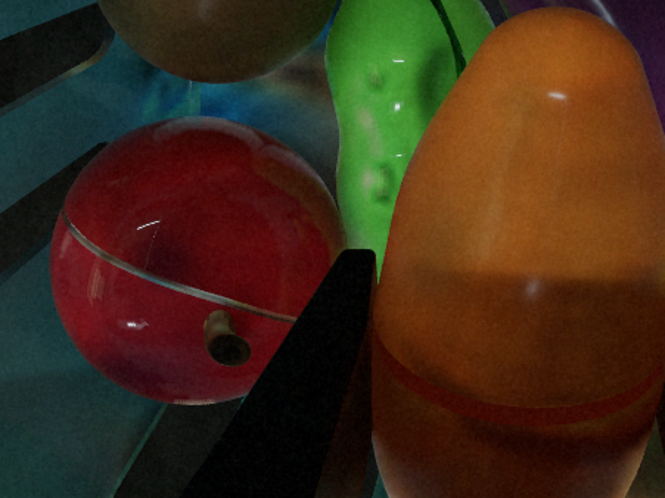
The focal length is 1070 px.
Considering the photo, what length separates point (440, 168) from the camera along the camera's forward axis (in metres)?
0.10

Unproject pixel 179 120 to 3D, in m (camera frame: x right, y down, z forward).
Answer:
(-0.028, -0.024, 0.197)

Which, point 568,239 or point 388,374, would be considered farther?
point 388,374

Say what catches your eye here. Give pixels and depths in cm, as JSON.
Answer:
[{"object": "orange toy food", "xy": [553, 133], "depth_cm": 9.6}, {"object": "red toy fruit", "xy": [201, 224], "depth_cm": 18.3}]

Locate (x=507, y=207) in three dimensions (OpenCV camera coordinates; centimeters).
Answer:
(1.6, -0.4, 9.9)

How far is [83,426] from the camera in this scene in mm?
211

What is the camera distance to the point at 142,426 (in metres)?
0.21

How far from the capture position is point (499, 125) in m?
0.10

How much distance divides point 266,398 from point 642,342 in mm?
39

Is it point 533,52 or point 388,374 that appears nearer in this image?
point 533,52

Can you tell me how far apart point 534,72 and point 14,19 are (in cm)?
11.1

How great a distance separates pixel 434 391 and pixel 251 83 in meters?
0.12

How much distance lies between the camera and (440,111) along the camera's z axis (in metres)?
0.11

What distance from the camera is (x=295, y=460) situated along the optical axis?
10.3 centimetres

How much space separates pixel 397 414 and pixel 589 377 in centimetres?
2.4

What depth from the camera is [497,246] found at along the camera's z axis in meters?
0.10

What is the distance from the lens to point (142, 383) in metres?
0.19
